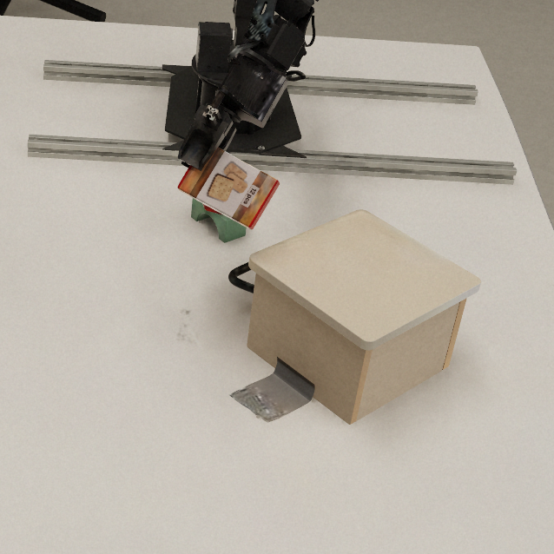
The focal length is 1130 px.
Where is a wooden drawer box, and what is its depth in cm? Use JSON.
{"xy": [397, 335], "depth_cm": 94.4}
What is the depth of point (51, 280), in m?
1.15
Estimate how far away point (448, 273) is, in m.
1.01
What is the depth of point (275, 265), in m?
1.00
